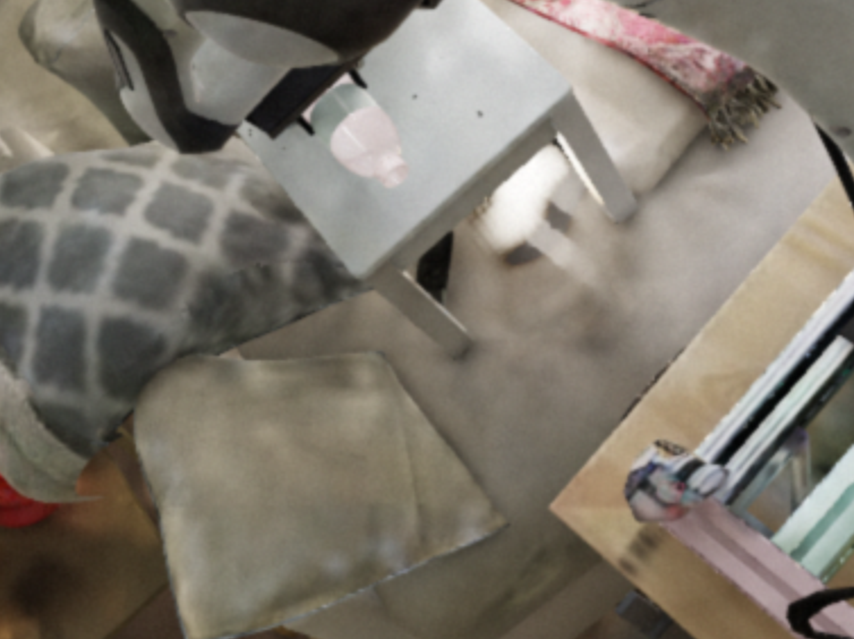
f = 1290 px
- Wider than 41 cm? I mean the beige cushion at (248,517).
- nope
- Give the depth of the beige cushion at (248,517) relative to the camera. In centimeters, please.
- 124 cm
